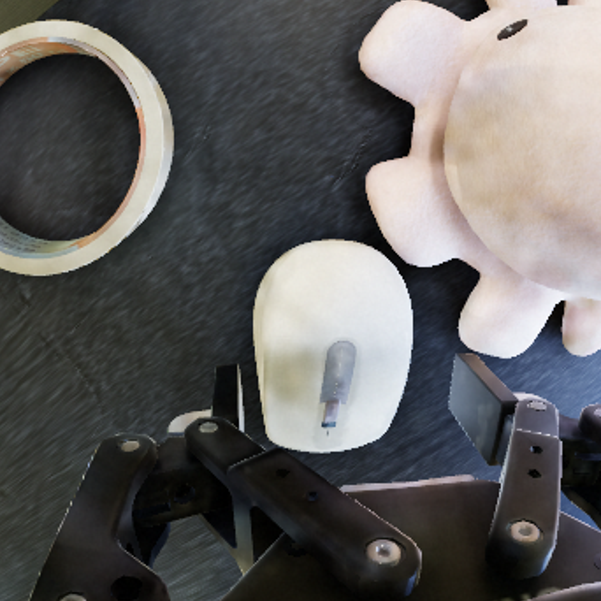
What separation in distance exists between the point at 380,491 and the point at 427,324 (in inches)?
5.18

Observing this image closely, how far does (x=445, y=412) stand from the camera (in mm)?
231

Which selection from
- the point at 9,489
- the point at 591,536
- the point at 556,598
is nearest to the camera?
the point at 556,598

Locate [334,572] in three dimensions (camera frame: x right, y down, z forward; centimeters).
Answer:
(0.6, 4.3, 7.1)

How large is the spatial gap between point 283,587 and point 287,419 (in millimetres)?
124

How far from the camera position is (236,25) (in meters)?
0.173

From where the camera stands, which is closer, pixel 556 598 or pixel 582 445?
pixel 556 598

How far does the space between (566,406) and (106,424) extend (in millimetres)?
235

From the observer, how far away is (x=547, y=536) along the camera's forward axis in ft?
0.230

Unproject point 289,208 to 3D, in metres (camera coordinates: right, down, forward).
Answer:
(-0.004, -0.036, 0.196)

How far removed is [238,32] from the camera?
17.4cm

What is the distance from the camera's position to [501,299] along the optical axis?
18.5 centimetres

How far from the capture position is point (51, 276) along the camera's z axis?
192 mm

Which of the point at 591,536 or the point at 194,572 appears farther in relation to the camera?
the point at 194,572

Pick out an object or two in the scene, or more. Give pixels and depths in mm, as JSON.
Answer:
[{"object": "white computer mouse", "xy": [340, 373], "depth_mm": 182}]

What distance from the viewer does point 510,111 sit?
12.6 centimetres

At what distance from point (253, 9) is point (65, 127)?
0.278 ft

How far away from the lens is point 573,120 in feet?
0.370
